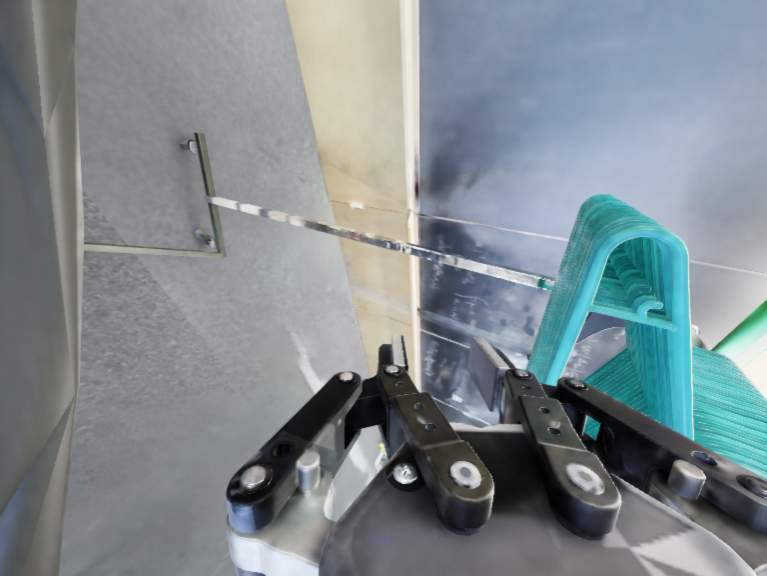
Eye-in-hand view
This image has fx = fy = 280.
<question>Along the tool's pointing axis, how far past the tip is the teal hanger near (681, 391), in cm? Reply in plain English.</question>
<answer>Counting only the direction the gripper points, the teal hanger near (681, 391) is ahead of the jaw tips by 2.6 centimeters.</answer>
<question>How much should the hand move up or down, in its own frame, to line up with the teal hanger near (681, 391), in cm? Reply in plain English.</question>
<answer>For the arm to point straight at the teal hanger near (681, 391), its up/down shift in the gripper frame is 4.5 centimeters down.</answer>
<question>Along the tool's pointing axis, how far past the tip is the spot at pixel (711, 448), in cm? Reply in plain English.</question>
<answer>Counting only the direction the gripper points, the spot at pixel (711, 448) is ahead of the jaw tips by 5.4 centimeters.</answer>
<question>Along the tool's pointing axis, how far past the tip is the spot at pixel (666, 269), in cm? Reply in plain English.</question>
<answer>Counting only the direction the gripper points, the spot at pixel (666, 269) is ahead of the jaw tips by 3.3 centimeters.</answer>
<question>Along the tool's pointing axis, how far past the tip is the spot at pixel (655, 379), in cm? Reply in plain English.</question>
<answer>Counting only the direction the gripper points, the spot at pixel (655, 379) is ahead of the jaw tips by 8.9 centimeters.</answer>
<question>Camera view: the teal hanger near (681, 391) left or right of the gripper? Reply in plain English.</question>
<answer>To reach the teal hanger near (681, 391), the hand has to go right.</answer>
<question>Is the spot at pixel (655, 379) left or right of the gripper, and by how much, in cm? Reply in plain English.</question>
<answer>The side-to-side move that centers the gripper on the spot at pixel (655, 379) is 22.9 centimeters to the right.</answer>
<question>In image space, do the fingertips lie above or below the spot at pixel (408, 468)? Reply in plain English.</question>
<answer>In the 2D image, the fingertips are above the spot at pixel (408, 468).</answer>
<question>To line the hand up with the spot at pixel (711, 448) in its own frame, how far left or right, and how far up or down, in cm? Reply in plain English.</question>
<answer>The sideways and vertical offset from the gripper's axis to the spot at pixel (711, 448) is 25.5 centimeters to the right and 11.9 centimeters down.</answer>
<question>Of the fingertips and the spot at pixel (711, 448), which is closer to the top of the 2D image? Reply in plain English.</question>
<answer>The fingertips are nearer the top of the 2D image than the spot at pixel (711, 448).</answer>
